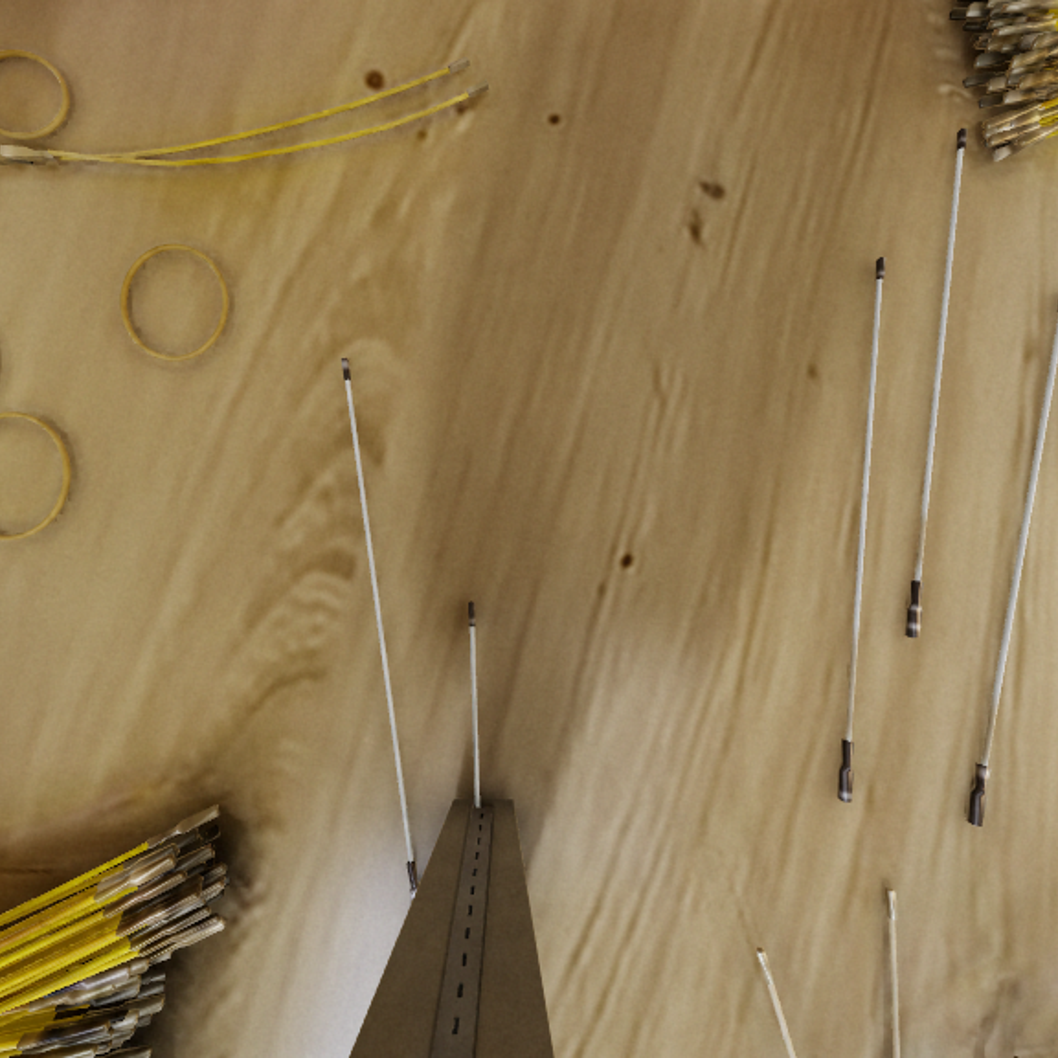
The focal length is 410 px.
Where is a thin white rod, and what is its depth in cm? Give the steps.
Pixel: (847, 772)
Edges: (844, 802), (877, 259)
Size in pixels = √((877 - 844)² + (802 - 259)²) = 544 px
Actual size ≈ 13.4 cm
Depth = focal length × actual size / size in pixels = 410 × 13.4 / 544 = 10.1 cm
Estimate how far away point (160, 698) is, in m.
0.10
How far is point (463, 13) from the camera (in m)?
0.11
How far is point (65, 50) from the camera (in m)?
0.11
